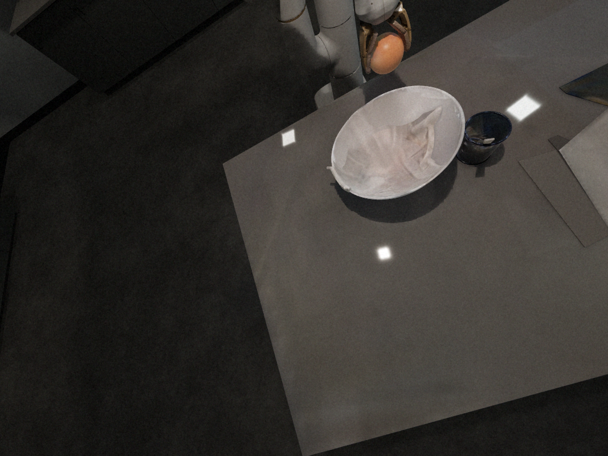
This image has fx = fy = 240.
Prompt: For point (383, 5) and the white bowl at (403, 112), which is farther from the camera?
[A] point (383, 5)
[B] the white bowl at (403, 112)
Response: B

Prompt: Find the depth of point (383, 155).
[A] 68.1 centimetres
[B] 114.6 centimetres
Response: A

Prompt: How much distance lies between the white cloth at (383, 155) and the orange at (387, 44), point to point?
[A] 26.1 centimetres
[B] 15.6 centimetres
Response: A

